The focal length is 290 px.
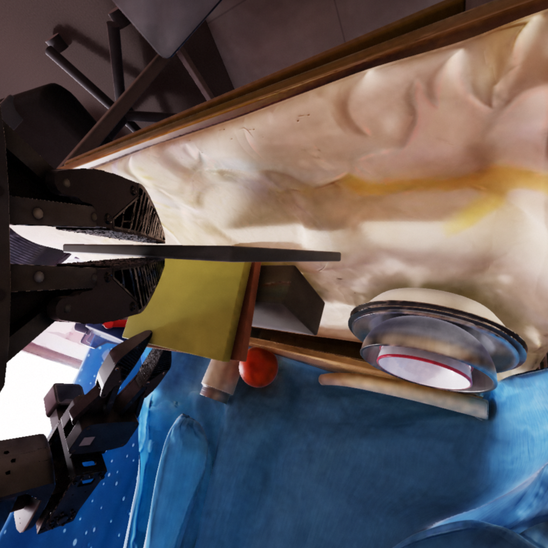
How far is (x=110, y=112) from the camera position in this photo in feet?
1.99

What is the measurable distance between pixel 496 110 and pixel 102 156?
0.32 meters

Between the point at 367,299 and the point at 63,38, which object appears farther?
the point at 63,38

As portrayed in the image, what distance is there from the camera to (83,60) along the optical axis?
3.438 feet

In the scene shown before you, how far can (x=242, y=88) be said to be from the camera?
1.016 ft

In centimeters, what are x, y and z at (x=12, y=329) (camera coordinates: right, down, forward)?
(-8.2, 1.7, 9.0)

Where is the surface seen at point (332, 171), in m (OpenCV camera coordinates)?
(0.040, -0.071, 0.203)

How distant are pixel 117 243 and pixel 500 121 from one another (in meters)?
0.50

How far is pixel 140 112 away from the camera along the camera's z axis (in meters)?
1.05

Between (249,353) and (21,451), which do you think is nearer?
(21,451)

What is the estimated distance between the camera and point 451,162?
162mm

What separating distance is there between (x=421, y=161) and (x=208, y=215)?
0.727 ft

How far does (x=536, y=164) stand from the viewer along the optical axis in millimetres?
137

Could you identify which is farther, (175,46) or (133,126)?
(133,126)

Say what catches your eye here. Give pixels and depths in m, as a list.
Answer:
- round fruit [259,359]: 0.507 m
- long beige roll [482,407]: 0.340 m
- plate [463,304]: 0.265 m
- black case [285,312]: 0.348 m

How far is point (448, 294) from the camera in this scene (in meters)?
0.28

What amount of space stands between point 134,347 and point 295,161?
31.2 centimetres

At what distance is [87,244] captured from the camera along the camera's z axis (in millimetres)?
225
